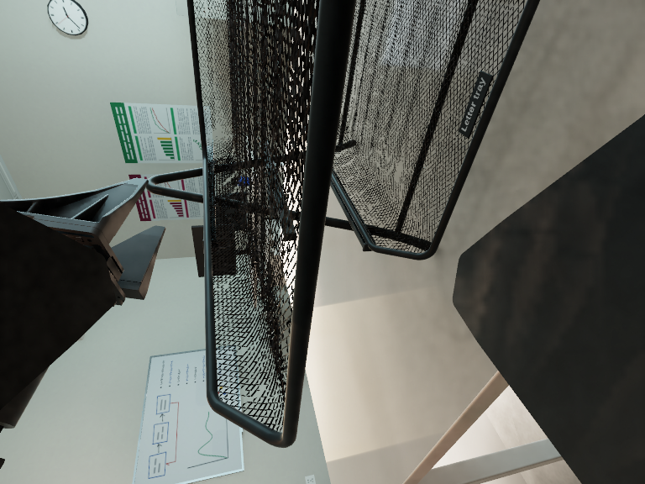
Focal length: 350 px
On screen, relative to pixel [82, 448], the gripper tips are higher.
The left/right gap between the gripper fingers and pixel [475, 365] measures 14 cm right.
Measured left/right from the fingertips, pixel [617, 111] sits 16 cm right.
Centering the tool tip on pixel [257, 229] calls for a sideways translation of 3 cm left.
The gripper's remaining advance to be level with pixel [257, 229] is 12 cm.
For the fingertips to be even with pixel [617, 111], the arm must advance 13 cm.
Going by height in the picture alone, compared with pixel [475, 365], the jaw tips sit higher.
